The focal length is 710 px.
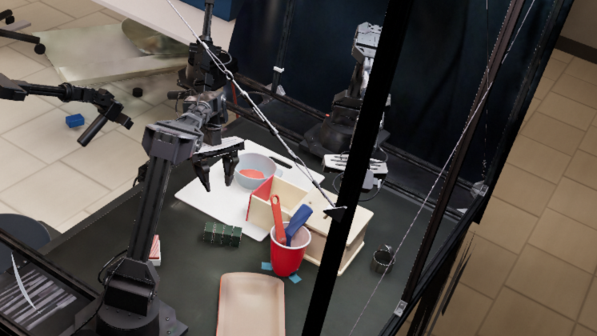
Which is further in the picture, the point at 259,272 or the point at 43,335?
the point at 259,272

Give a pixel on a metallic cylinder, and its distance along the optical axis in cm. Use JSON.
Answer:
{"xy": [378, 270], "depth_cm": 176.3}

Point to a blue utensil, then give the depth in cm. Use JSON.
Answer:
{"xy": [305, 214], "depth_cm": 168.3}

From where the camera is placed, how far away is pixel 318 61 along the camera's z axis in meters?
2.242

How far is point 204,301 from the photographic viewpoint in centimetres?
159.8

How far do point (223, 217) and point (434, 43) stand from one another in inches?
31.36

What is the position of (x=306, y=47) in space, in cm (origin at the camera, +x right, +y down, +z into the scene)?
(2.4, -37.9, 224.1)

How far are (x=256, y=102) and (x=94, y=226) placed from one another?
890 mm

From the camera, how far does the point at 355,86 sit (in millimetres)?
1998

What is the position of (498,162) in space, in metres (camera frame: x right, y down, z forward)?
(0.569, -0.015, 2.033)

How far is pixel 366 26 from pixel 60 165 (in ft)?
5.848

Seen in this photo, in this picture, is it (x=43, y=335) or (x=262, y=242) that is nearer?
(x=43, y=335)

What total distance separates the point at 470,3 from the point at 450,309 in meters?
1.343

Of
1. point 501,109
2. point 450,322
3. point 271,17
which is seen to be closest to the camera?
point 501,109

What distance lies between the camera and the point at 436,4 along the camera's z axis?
1.980m

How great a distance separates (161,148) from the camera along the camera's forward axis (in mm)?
1336

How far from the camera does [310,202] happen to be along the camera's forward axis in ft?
5.836

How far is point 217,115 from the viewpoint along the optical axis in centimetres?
168.2

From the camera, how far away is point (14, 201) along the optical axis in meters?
2.860

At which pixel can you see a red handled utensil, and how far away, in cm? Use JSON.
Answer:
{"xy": [280, 238], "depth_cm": 167.4}
